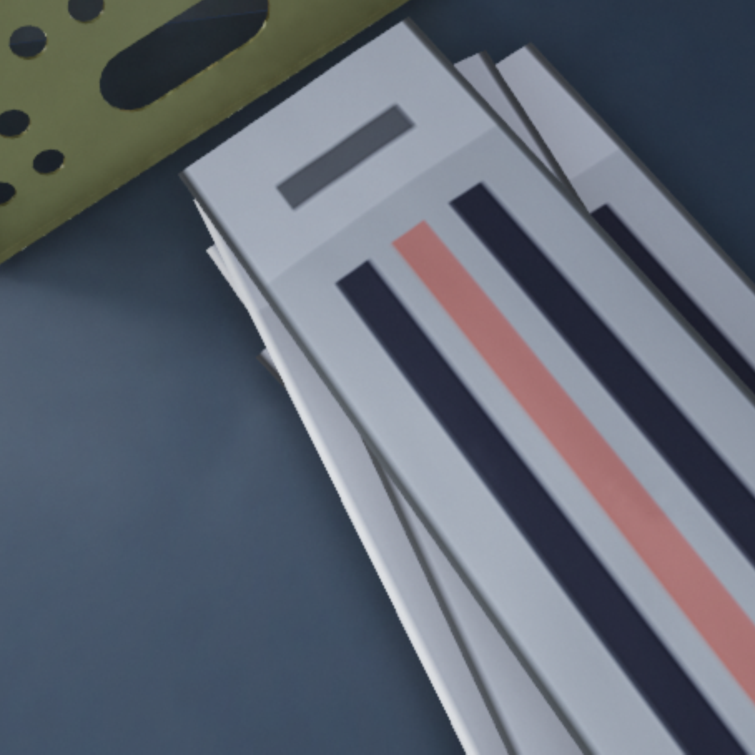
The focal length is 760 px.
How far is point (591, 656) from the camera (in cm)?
13.0
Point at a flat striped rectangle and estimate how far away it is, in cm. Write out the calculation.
Location: (559, 476)
Edge pixels: (461, 580), (713, 350)
Size in pixels = sqrt((713 - 461)^2 + (580 - 350)^2) = 341 px
Actual size ≈ 6.4 cm
Depth = focal length * actual size / size in pixels = 760 * 6.4 / 341 = 14.3 cm
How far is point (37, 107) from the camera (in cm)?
17.8
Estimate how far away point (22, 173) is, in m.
0.190
